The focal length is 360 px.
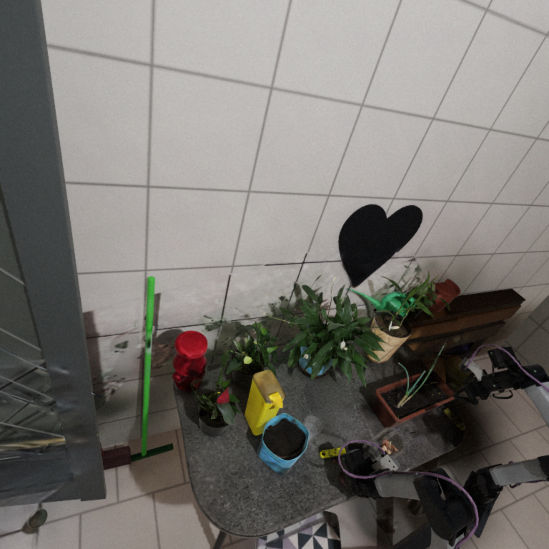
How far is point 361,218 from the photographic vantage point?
144.0cm

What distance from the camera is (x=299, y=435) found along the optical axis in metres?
1.25

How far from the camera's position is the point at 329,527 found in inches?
55.40

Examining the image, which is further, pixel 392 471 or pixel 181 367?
pixel 181 367

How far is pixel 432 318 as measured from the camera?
198.6 cm

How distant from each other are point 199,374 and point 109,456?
84.3 cm

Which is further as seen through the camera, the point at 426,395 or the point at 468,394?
the point at 426,395

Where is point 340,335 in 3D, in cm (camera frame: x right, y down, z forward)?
(25.8, 23.8, 139.1)

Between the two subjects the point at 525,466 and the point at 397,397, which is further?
the point at 397,397

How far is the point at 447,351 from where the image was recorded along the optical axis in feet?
9.12

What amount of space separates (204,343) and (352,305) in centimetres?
62.4

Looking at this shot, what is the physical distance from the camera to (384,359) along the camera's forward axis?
1.69 metres

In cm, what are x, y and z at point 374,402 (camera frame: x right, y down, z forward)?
(41.2, 52.6, 146.4)

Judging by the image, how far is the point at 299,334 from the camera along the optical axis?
1331 millimetres

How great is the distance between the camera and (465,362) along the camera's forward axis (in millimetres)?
1252

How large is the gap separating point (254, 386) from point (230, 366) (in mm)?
137

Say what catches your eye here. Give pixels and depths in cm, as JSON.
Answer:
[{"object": "red anthurium", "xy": [216, 409], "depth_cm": 116.9}, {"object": "potted anthurium", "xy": [239, 367], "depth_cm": 131.9}, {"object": "red hydrant ornament", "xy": [191, 357], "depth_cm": 123.2}, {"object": "brown rectangular planter", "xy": [380, 403], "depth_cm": 142.7}, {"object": "peace lily", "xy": [334, 341], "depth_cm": 129.6}]

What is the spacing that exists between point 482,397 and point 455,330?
1152mm
